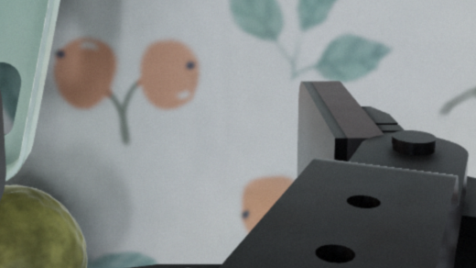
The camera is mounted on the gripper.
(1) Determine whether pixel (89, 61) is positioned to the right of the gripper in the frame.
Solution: No
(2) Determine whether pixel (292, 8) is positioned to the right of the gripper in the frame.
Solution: Yes
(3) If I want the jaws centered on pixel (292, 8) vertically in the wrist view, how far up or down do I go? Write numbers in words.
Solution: Up: eleven millimetres
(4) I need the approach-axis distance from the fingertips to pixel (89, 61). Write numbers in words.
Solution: One hundred twelve millimetres
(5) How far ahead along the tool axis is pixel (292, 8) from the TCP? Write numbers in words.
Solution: One hundred thirteen millimetres
